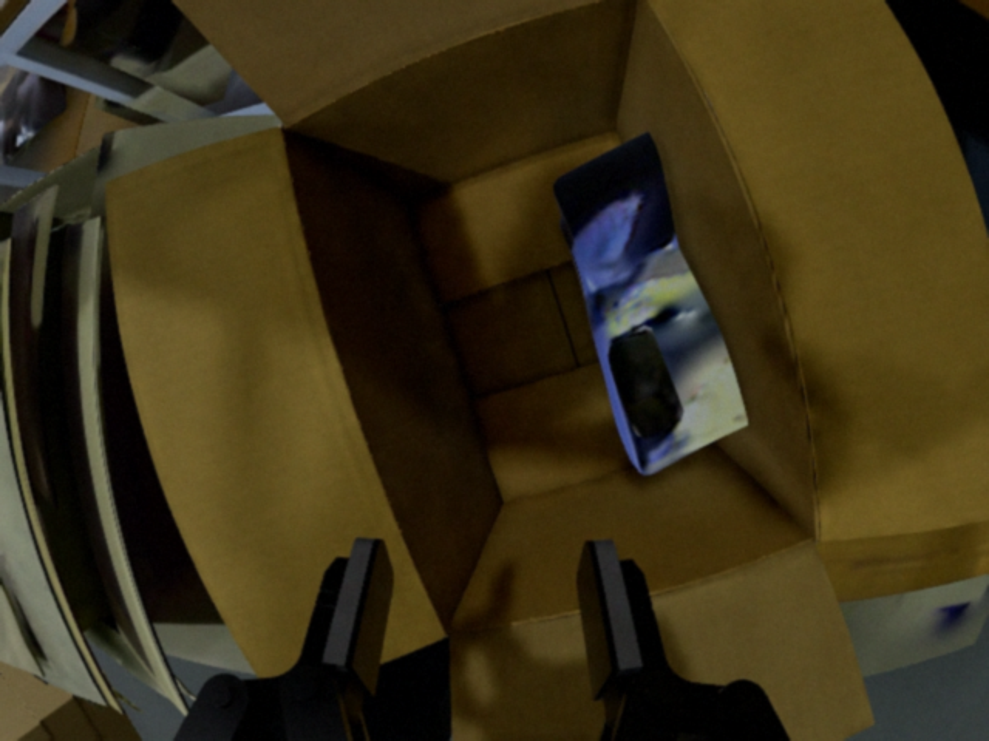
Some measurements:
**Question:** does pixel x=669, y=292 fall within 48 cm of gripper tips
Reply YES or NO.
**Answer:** YES

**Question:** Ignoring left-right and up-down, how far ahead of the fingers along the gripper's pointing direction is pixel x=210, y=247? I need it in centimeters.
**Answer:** 13.4 cm along the approach axis.

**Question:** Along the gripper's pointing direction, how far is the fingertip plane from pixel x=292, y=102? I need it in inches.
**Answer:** Still 7.2 in.

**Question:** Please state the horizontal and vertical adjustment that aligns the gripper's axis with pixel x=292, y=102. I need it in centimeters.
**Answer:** Go 10.8 cm left and 12.3 cm up.

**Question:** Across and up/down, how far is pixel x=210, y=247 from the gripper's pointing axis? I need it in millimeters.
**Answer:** Shift 144 mm left and 54 mm up.

